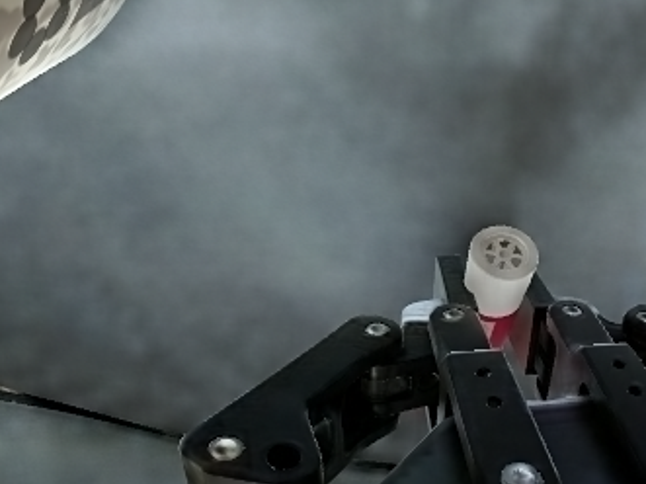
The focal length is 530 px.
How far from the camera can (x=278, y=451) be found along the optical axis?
3.28 inches

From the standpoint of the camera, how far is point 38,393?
247 mm

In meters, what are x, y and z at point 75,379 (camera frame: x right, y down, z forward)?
(-0.118, 0.067, 0.231)

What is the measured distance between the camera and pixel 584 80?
141 mm

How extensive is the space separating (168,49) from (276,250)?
0.246 feet

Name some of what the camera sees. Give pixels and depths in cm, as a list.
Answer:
- marker (504, 287): 12.8 cm

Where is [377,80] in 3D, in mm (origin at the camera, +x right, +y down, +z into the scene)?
(16, -47, 150)

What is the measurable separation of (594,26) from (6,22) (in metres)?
0.147

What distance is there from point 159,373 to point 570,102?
7.51 inches

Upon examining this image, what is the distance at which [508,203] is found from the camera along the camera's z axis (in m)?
0.166

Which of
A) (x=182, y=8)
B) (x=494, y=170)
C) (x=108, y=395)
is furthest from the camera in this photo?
(x=108, y=395)

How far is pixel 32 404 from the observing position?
0.254 m

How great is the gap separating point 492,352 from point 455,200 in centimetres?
7.8

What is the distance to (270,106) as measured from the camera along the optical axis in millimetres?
157

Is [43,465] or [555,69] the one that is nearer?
[555,69]

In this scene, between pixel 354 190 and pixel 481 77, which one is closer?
pixel 481 77

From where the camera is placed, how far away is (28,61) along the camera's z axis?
3.68 inches

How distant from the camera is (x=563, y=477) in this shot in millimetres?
73
